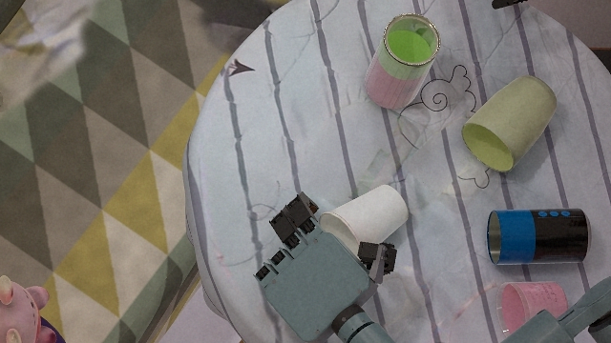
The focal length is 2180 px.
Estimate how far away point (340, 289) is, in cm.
248.3
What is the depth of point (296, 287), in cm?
250.3
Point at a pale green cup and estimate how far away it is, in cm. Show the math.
Location: (516, 125)
Edges: (476, 158), (548, 86)
Size in the image = √((548 − 476)² + (158 − 86)²) = 102 px
Actual size ≈ 12.7 cm
Distance = focal length × actual size ÷ size in the image = 2180 × 12.7 ÷ 102 = 271.4 cm
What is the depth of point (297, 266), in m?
2.509
